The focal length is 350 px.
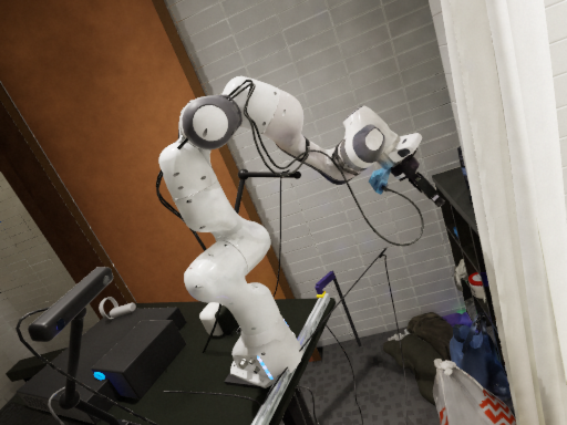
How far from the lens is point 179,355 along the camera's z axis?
1.194 meters

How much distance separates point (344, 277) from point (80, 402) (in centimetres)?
154.9

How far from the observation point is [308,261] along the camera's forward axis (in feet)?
6.935

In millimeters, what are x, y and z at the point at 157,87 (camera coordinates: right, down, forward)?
(-607, -602, 1702)

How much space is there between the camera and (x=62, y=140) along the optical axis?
1.859 metres

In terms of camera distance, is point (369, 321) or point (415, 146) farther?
point (369, 321)

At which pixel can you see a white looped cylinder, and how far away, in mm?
(123, 308), 1460 mm

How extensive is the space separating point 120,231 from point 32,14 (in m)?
1.127

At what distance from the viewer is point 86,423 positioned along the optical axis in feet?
3.469

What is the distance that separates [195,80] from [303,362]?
1332 millimetres

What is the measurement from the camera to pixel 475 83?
0.741 meters

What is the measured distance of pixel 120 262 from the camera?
2.112 metres

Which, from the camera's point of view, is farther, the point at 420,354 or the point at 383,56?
the point at 420,354

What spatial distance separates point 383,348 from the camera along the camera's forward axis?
6.894 feet

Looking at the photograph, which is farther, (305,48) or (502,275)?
(305,48)

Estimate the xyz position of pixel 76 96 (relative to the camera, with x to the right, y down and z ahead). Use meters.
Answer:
(-1.033, -0.579, 1.764)

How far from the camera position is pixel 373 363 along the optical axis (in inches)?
80.61

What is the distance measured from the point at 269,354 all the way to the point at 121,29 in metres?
1.577
